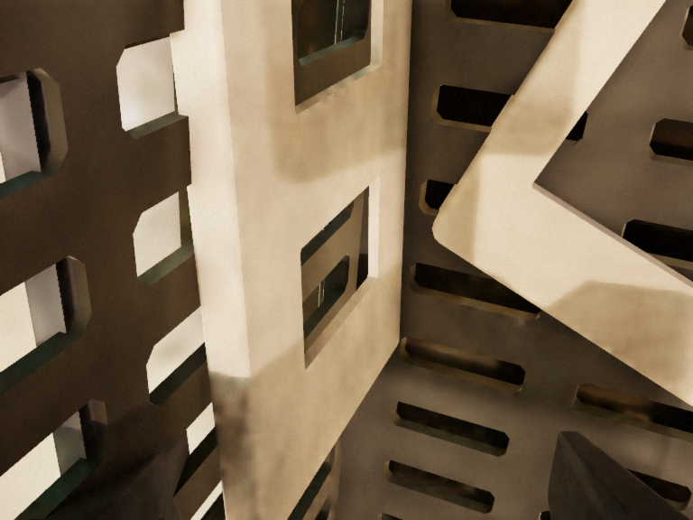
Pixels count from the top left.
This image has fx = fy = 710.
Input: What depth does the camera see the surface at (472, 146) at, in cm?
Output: Roughly 14.3cm
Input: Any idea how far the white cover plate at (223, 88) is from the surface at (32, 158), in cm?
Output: Roughly 2.4cm
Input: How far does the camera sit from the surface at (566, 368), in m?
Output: Roughly 0.158m
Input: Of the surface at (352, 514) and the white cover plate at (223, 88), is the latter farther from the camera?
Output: No
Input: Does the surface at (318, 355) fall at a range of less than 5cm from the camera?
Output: No
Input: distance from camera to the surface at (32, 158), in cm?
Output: Roughly 6.6cm
